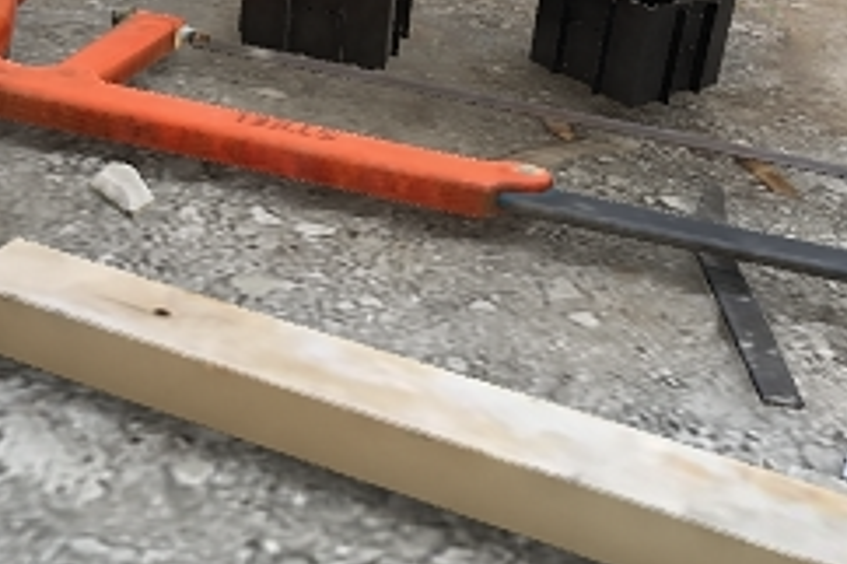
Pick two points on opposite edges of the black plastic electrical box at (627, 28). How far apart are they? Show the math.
Physical span ≈ 8.7 cm
Edges: (539, 6), (723, 52)
Span in the image = √((723 − 539)² + (52 − 6)²) = 190 px
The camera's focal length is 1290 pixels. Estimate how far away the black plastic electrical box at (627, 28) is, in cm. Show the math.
Distance from the camera = focal length × physical span ÷ span in the image = 1290 × 8.7 ÷ 190 = 59.1 cm
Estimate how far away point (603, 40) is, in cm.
55.9
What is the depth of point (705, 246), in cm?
42.3
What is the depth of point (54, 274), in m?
0.341
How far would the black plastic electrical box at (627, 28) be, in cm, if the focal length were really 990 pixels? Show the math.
Distance from the camera = focal length × physical span ÷ span in the image = 990 × 8.7 ÷ 190 = 45.3 cm
